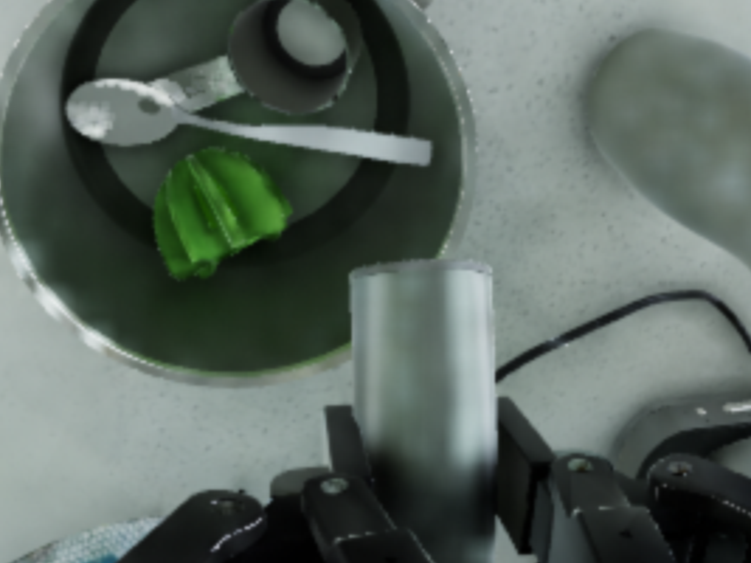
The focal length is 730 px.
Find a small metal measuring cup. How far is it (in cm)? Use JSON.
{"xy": [299, 40], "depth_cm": 30.9}
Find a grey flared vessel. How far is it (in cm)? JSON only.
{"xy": [642, 114], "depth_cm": 28.7}
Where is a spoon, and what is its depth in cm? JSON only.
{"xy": [105, 108], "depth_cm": 31.8}
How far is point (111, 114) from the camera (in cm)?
32.0
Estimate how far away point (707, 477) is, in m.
0.110
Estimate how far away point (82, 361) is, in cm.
39.8
